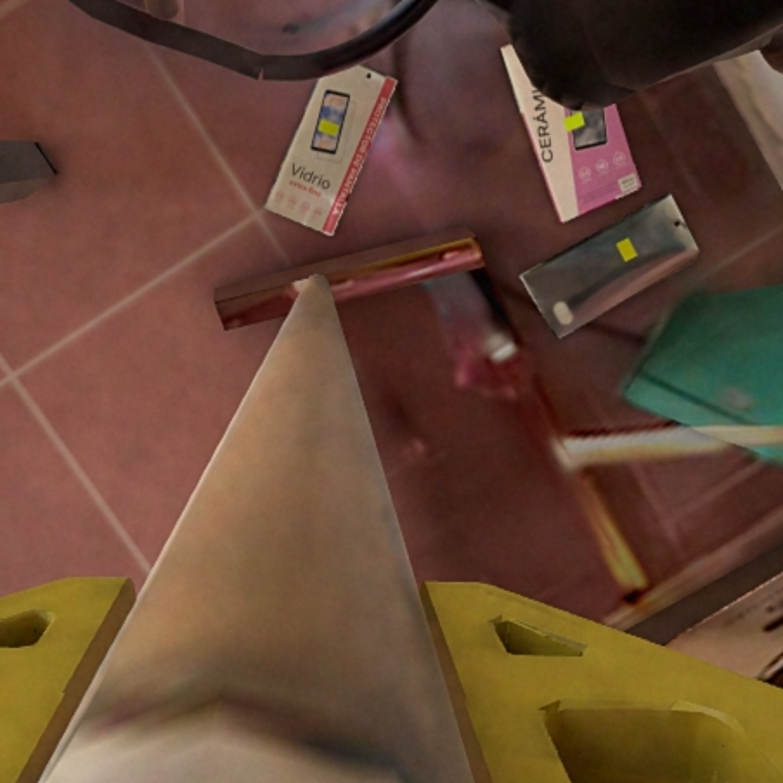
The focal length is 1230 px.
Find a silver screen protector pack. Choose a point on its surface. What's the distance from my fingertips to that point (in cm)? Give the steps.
Where the fingertips would meet: pixel (277, 634), depth ≈ 9.7 cm
Silver screen protector pack: pixel (645, 262), depth ≈ 128.9 cm
Forward = object depth - fingertip depth = 128.9 - 9.7 = 119.2 cm
Right of the fingertips ≈ 38.7 cm
Down from the fingertips ≈ -14.6 cm
Total distance = √(forward² + right² + down²) = √(119.2² + 38.7² + (-14.6)²) = 126.2 cm
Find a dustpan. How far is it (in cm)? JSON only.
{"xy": [754, 388], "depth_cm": 125.7}
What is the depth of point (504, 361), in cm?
131.0
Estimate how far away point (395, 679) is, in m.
0.06
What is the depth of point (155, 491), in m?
1.33
